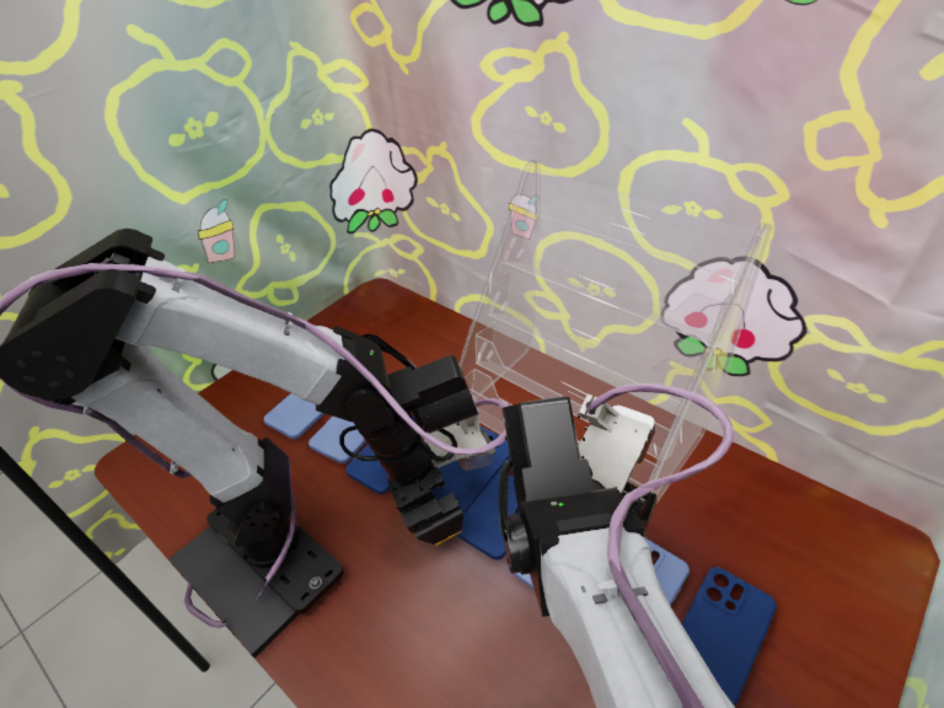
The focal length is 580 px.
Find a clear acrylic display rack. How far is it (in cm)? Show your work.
Location: (639, 269)
Endpoints: (488, 275), (737, 343)
Size in pixels = sqrt((737 - 488)^2 + (343 - 275)^2) = 258 px
Real size ≈ 32.9 cm
Depth = focal length * real size / size in pixels = 580 * 32.9 / 258 = 74.0 cm
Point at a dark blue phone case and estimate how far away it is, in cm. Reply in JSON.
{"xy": [724, 652], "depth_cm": 59.6}
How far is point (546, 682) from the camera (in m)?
0.596
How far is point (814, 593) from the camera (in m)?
0.644
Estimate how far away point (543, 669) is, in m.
0.606
